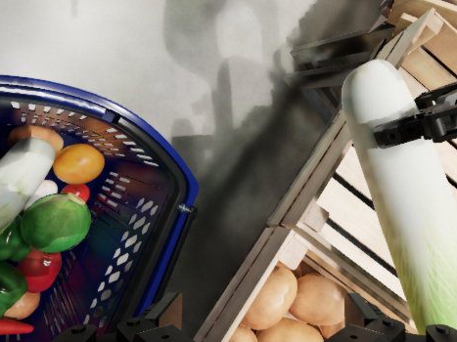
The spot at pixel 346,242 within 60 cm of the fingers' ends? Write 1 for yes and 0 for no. 1
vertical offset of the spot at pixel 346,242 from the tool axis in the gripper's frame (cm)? Down by 3.5 cm
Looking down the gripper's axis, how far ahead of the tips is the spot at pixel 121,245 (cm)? 35.1 cm
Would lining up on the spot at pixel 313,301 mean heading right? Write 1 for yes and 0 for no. 1
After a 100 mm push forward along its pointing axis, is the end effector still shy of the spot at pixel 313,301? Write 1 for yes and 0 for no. 1
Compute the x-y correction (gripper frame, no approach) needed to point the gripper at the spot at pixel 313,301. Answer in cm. Right by 6.0 cm, then down by 8.3 cm
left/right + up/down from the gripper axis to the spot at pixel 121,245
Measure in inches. Left by 9.1 in, then down by 1.2 in
